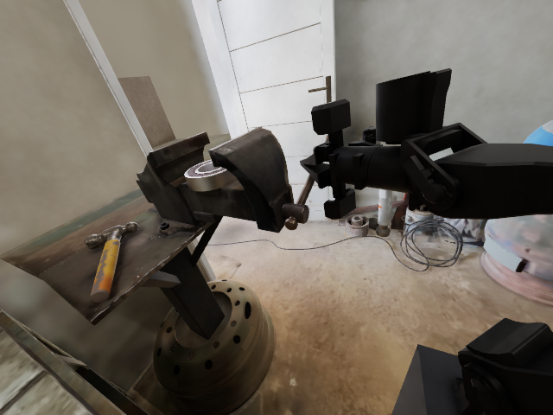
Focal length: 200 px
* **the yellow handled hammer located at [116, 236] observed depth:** 44.6 centimeters
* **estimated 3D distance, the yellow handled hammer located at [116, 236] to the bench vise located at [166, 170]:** 20.6 centimeters
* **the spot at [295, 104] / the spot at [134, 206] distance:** 117.4 centimeters
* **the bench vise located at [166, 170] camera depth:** 38.4 centimeters
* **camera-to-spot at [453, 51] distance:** 105.1 centimeters
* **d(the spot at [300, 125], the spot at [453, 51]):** 88.2 centimeters
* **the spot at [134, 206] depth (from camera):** 69.7 centimeters
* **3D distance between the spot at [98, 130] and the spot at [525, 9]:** 193.4 centimeters
